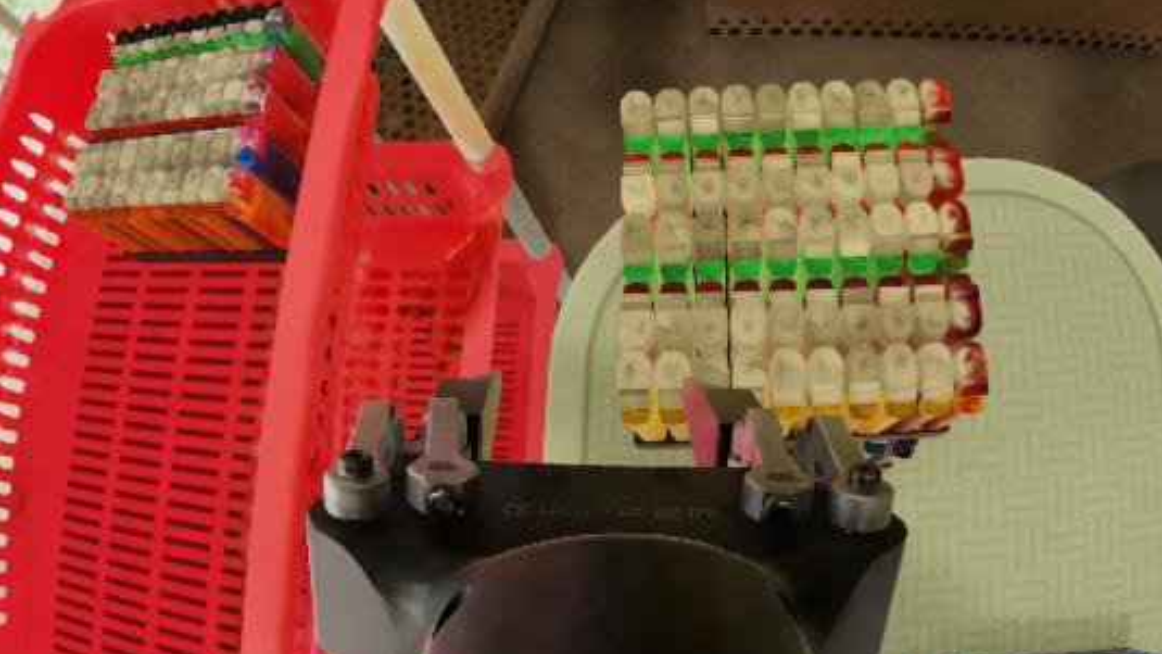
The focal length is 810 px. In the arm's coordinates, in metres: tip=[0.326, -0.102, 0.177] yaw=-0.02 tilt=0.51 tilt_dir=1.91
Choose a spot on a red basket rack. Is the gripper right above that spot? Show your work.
Red basket rack: at (181, 420)
Where the gripper would land: (648, 451)
Gap right in the image ≈ -0.258 m
Gap up in the image ≈ 0.000 m
Image right, in the arm's axes = (cos(yaw), sin(yaw)) = (cos(-0.02), sin(-0.02)) = (1.000, -0.020)
Image up, in the arm's axes = (-sin(yaw), cos(yaw)) = (0.020, 1.000)
Move = gap right × image right + gap up × image up = -0.258 × (1.000, -0.020) + 0.000 × (0.020, 1.000) = (-0.258, 0.005) m
Target = tip + move = (0.326, -0.102) + (-0.258, 0.005) = (0.068, -0.097) m
Distance to move = √((-0.258)² + 0.005²) = 0.258 m
Lined up (within 0.02 m)? 0.258 ≥ 0.02, so no
